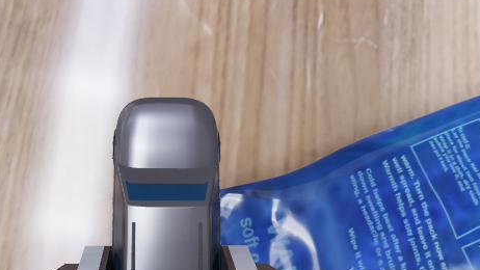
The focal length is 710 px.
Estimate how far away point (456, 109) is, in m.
0.309
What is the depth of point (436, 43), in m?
0.331
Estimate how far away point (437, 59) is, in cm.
32.9
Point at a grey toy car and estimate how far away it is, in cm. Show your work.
Location: (180, 223)
Edges: (112, 237), (221, 237)
Size in the image = 221 - 112 = 109 px
True size ≈ 2.8 cm
Depth = focal length × true size / size in the image = 710 × 2.8 / 109 = 18.2 cm
